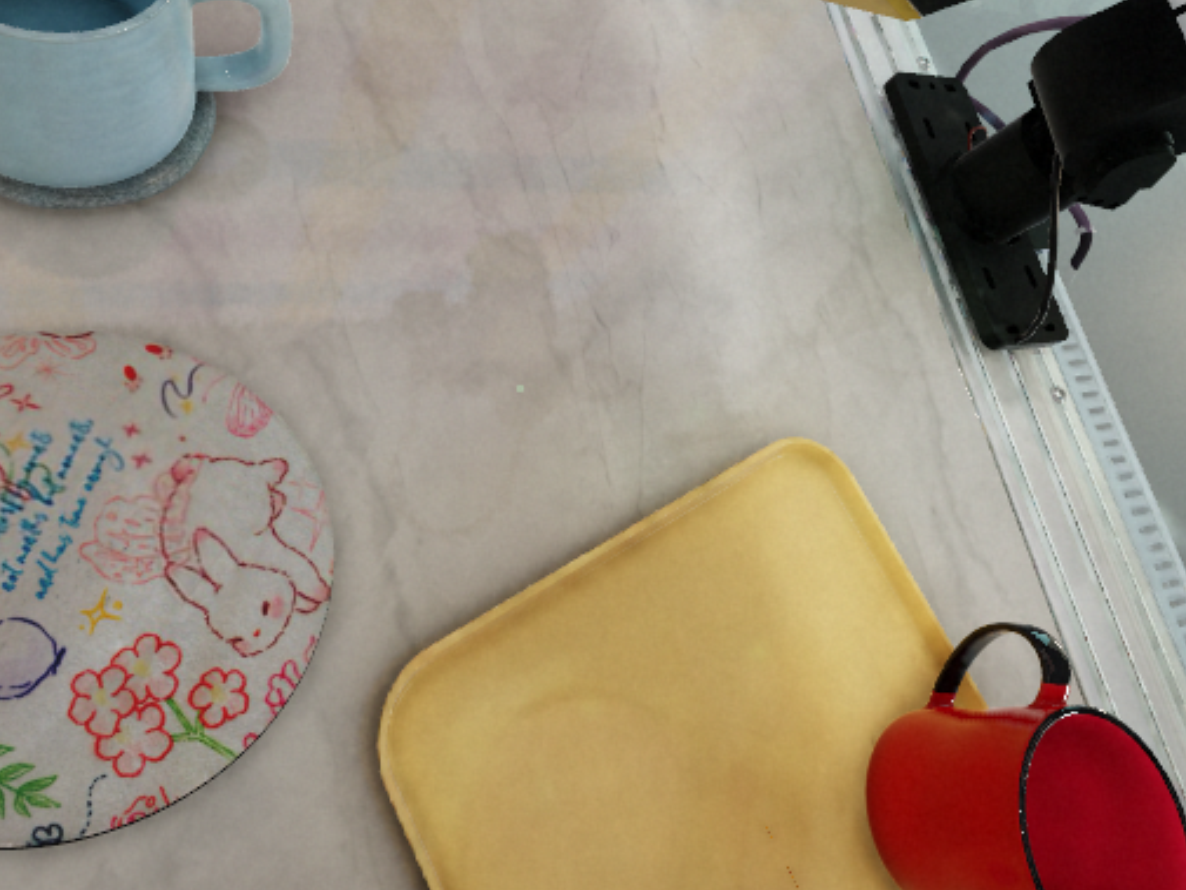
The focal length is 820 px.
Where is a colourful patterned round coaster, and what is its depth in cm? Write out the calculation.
Pixel: (163, 578)
Edge pixels: (55, 331), (55, 845)
Apparent span = 845 - 331 = 514 px
Physical span ~ 17.4 cm
Depth = focal length * physical span / apparent span = 820 * 17.4 / 514 = 27.8 cm
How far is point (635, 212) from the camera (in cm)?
45.3
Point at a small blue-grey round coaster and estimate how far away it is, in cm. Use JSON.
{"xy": [191, 151], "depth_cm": 36.0}
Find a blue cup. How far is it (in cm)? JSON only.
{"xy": [97, 55], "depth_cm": 27.7}
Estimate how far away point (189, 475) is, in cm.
31.5
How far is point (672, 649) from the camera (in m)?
0.360
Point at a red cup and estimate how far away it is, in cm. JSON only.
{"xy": [1076, 794], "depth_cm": 35.7}
